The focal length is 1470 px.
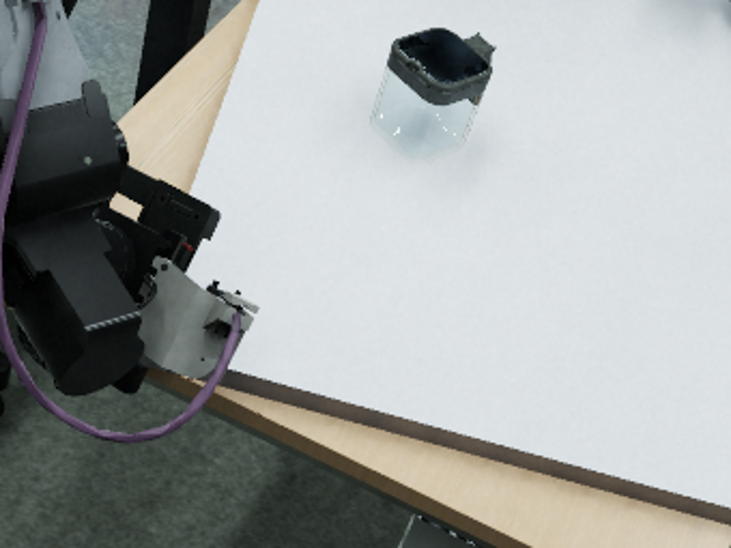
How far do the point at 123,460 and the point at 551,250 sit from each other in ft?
2.529

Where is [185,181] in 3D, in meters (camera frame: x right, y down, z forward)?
(-0.151, -0.078, 1.251)

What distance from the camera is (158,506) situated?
179.8 cm

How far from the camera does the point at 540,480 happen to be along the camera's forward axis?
43.41 inches

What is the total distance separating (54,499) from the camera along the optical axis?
176.8cm

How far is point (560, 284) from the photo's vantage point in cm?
124.4

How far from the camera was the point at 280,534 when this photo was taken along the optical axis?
71.38 inches

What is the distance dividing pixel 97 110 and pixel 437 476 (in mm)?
397

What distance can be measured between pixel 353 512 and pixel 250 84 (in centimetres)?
71.6

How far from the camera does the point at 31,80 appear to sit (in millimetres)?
807

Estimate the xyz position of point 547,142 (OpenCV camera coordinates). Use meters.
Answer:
(0.171, -0.123, 1.388)

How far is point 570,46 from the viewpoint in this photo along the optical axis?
59.83 inches

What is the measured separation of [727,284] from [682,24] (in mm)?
417

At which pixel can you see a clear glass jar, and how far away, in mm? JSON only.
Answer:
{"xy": [426, 127], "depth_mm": 1283}

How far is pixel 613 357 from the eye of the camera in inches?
46.98
